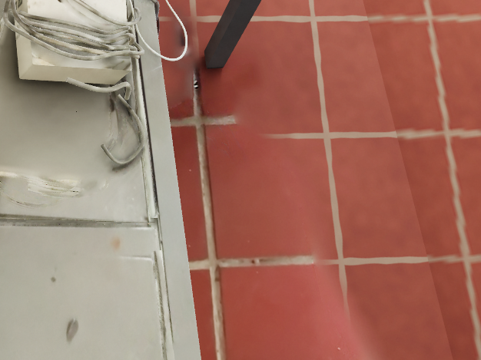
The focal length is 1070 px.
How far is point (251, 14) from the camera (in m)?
2.232
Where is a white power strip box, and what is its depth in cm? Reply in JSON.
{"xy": [83, 52], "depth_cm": 149.4}
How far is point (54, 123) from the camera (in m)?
1.557
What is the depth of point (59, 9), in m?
1.504
